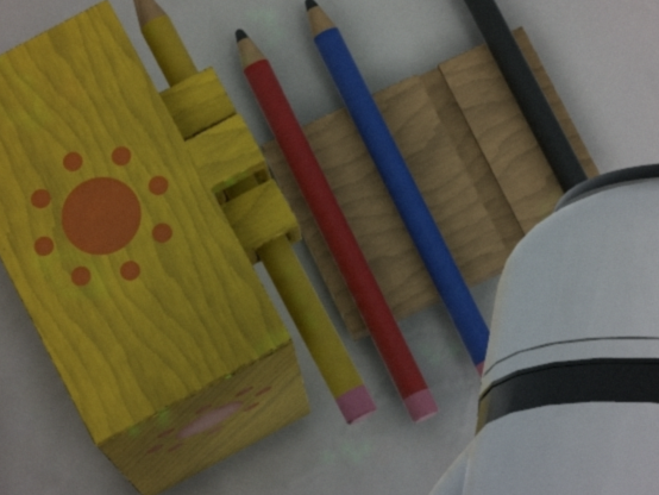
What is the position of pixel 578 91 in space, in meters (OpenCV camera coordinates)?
(0.075, -0.047, 0.620)

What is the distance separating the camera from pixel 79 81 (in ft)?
1.70

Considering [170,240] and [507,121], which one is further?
[507,121]

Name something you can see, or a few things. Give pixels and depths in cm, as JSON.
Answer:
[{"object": "black pencil", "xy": [550, 143], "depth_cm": 59.9}, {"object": "yellow pencil", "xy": [347, 381], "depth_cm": 50.5}, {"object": "blue pencil", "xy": [421, 232], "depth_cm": 59.3}, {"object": "red pencil", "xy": [349, 252], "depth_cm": 59.2}, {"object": "yellow box", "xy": [70, 187], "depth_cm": 51.1}]

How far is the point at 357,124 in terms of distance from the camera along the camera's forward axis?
0.60 metres

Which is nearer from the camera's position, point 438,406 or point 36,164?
point 36,164

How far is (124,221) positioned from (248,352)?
0.150ft

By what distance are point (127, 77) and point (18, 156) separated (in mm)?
34

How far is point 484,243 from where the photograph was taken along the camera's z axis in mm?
598

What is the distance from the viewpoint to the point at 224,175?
1.672 feet

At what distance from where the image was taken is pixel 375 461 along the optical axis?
23.38 inches

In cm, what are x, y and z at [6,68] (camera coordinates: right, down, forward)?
(-8.2, -4.5, 52.0)

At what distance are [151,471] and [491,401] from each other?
0.33 m

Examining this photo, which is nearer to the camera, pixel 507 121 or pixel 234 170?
pixel 234 170

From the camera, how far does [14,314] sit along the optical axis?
0.61 meters

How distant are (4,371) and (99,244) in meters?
0.11

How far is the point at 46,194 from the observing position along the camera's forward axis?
51.1 cm

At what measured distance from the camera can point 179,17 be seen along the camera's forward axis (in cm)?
63.1
